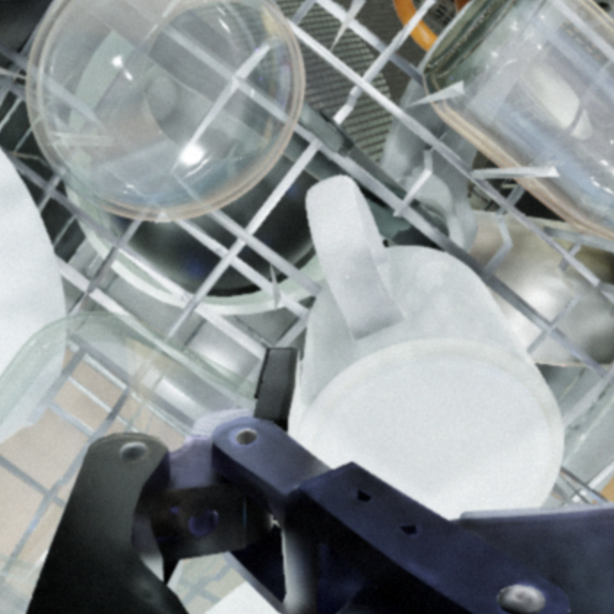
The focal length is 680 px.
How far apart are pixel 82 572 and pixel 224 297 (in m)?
0.500

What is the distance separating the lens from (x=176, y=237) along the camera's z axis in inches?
19.31

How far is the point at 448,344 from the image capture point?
0.589 ft

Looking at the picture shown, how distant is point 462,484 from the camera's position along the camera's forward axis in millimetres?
198

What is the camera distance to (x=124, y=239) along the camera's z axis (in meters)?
0.281

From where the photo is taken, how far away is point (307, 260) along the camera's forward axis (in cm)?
57.4

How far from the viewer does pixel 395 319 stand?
0.193m

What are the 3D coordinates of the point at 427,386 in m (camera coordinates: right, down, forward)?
(0.034, 0.023, 0.187)

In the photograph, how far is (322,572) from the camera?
0.307ft

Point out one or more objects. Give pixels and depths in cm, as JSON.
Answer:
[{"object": "dishwasher rack", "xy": [414, 173], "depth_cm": 31.7}, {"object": "clear glass container", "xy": [135, 75], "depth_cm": 14.2}]

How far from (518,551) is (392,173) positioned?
0.814 ft

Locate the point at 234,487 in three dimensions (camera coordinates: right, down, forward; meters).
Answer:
(-0.012, 0.031, 0.112)

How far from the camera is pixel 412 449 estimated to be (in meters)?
0.194
